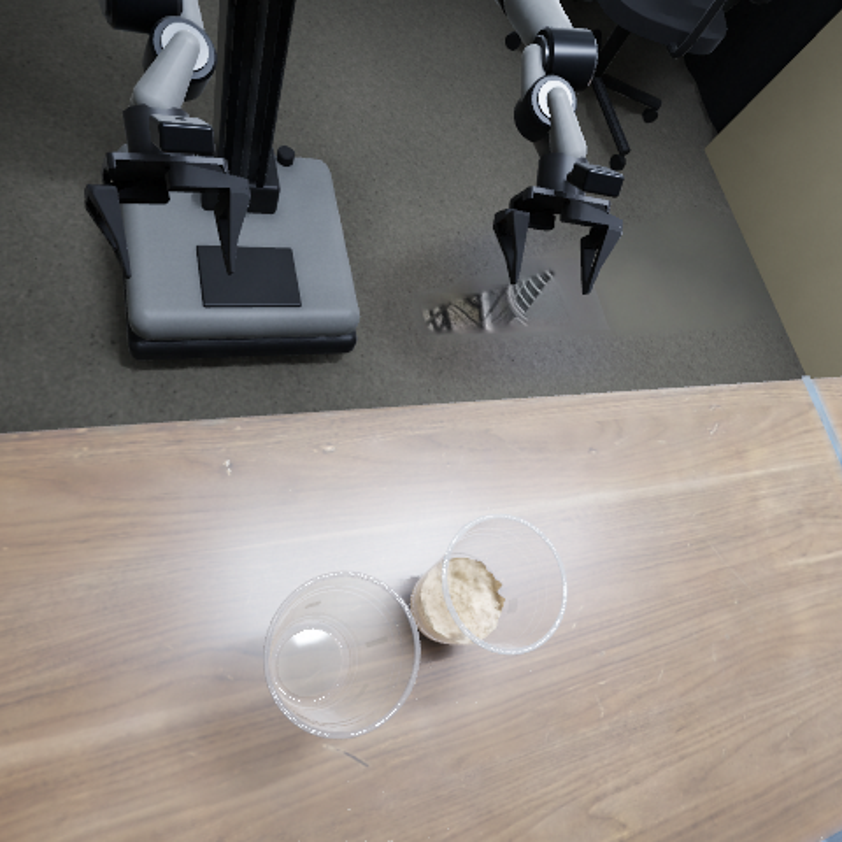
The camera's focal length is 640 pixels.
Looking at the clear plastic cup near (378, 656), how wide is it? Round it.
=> 9 cm
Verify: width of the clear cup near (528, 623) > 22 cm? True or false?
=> false
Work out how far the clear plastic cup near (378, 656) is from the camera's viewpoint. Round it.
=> 45 cm
